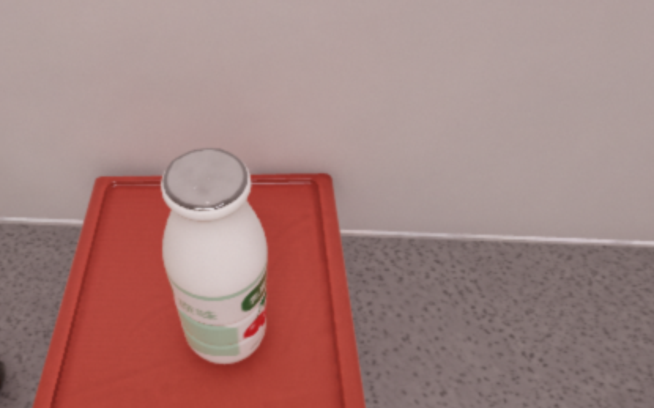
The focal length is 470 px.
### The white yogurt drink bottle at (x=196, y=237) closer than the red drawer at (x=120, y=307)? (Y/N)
Y

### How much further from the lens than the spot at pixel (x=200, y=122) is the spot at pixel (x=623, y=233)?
0.134 m

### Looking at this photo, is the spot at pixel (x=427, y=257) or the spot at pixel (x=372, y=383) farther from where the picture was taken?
the spot at pixel (x=427, y=257)

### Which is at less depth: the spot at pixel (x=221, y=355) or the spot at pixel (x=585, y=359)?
the spot at pixel (x=221, y=355)

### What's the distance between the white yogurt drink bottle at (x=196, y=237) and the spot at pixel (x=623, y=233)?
0.418 m

